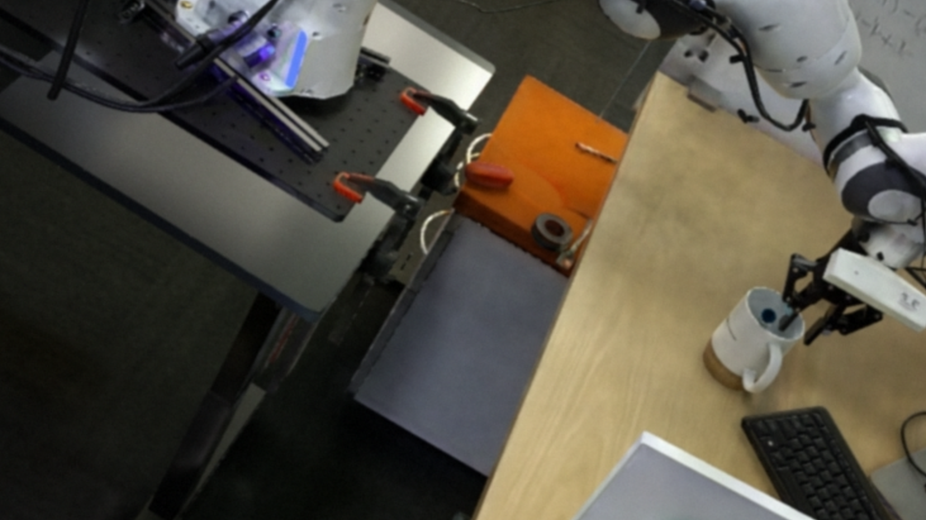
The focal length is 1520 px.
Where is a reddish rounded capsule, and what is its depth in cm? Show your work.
Pixel: (480, 168)
Edges: (463, 169), (514, 179)
Span in the image = sqrt((514 - 463)^2 + (179 - 169)^2) = 52 px
Physical span ≈ 8.5 cm
Depth = focal length * physical span / span in the image = 1520 * 8.5 / 52 = 248.5 cm
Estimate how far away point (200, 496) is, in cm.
248.2
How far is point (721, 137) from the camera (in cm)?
235.4
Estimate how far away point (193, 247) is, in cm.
162.7
